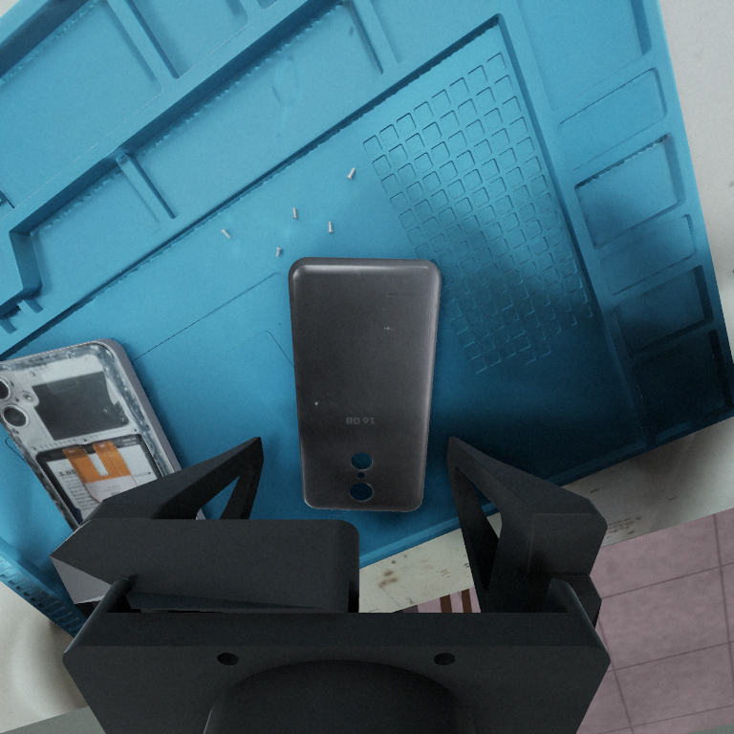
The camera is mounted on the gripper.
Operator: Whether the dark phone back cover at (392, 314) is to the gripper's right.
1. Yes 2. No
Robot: 1. Yes
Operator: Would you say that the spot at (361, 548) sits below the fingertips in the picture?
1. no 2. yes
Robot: 2. yes
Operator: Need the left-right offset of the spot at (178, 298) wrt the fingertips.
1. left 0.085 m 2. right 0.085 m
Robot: 1. left 0.085 m
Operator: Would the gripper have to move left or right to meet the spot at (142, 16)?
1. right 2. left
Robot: 2. left
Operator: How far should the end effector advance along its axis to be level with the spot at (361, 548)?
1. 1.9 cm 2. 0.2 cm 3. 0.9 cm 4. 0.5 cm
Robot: 1. 1.9 cm
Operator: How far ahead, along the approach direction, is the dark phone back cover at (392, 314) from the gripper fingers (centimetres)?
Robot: 2.2 cm
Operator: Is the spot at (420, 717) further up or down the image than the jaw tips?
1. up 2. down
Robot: 2. down
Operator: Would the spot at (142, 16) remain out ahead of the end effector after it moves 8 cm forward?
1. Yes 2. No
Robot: 2. No
